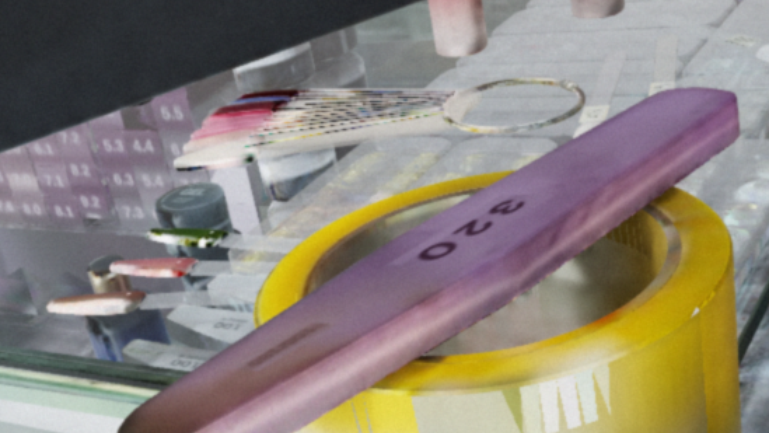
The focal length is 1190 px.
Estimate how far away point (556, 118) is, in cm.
46.0
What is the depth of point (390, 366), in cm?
23.4
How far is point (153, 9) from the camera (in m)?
0.122
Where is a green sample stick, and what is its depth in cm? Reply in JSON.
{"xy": [206, 237], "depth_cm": 43.7}
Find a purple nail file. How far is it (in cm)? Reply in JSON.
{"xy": [514, 224], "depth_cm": 25.7}
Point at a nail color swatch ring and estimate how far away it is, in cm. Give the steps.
Location: (250, 118)
Edges: (190, 136), (581, 88)
Apparent size = sqrt((581 - 190)**2 + (136 - 88)**2) = 394 px
Actual size ~ 16.6 cm
Depth = focal length * actual size / apparent size = 1190 * 16.6 / 394 = 50.1 cm
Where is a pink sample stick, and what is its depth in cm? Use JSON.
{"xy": [147, 265], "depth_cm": 42.6}
